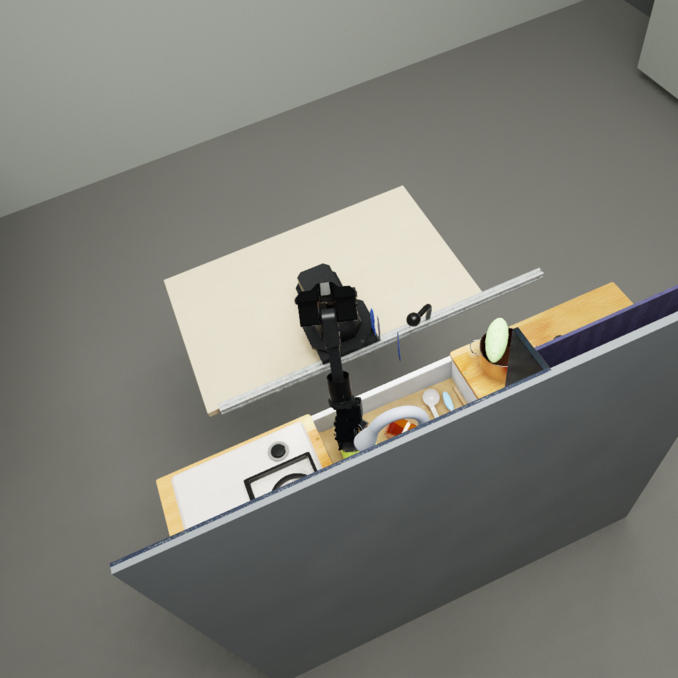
the spot at pixel (563, 539) depth estimate: 1.78 metres
closer to camera (the spot at pixel (17, 320) vs the green bumpy bitter melon at (496, 334)): The green bumpy bitter melon at (496, 334)
camera range to the spot at pixel (303, 547): 1.07 metres
the spot at pixel (142, 238) distance from lens: 2.85 metres
the spot at pixel (423, 257)/the stove burner grate at (289, 463) closer to camera: The stove burner grate at (289, 463)
the green bumpy bitter melon at (496, 334) to the spot at pixel (17, 320) straight line: 2.15 metres
Euclidean distance the spot at pixel (142, 238) to the stove burner grate at (289, 463): 1.88 metres
